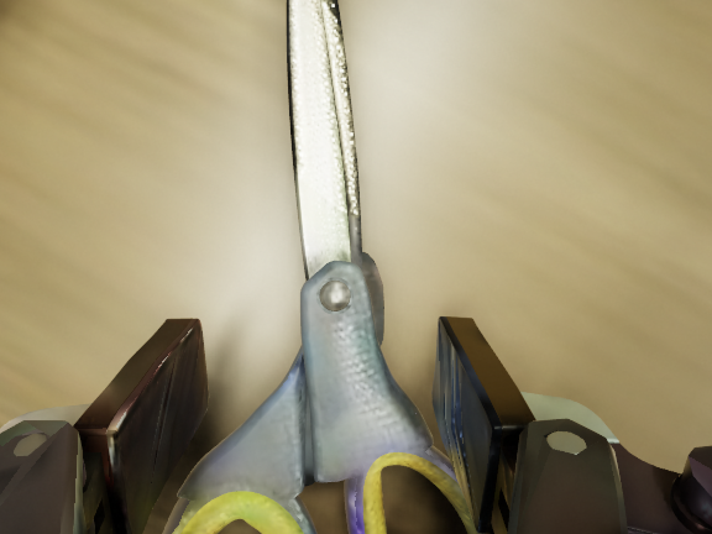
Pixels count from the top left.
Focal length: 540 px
Query: Give the depth of the spot at column 198, row 345 relative to the camera. Use centimeters.
Result: 10.7 cm
Query: Compute the depth of the spot at column 79, row 472 in camera coordinates. Use centimeters.
Result: 6.6 cm
Query: The yellow handled scissors located at column 366, row 430 and the spot at column 686, row 528: which one is nearer to the camera?
Result: the spot at column 686, row 528
